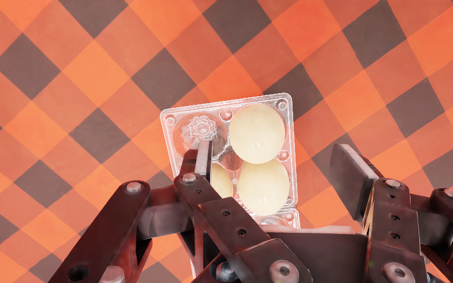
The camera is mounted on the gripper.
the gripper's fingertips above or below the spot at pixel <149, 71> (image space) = below
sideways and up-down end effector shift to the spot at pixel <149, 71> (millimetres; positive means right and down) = -87, -24
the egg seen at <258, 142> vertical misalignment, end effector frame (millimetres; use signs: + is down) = 14
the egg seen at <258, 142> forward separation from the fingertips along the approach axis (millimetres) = 48
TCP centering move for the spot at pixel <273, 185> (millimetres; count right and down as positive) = 14, 52
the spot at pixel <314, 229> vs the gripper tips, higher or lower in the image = lower
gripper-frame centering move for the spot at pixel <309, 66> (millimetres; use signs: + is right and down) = 49, -28
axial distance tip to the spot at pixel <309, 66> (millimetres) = 115
